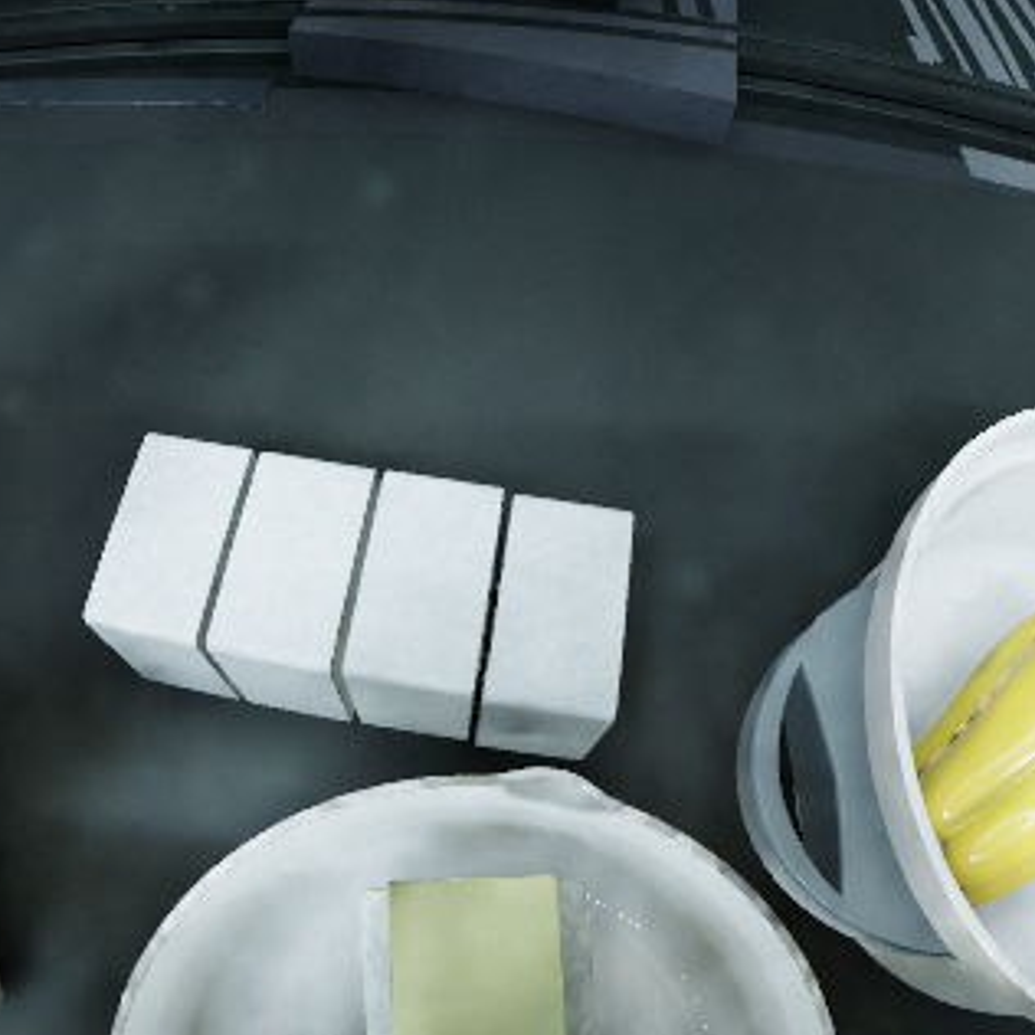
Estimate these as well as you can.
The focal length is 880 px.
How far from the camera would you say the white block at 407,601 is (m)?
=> Around 0.140 m
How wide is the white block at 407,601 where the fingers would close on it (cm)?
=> Around 2.1 cm
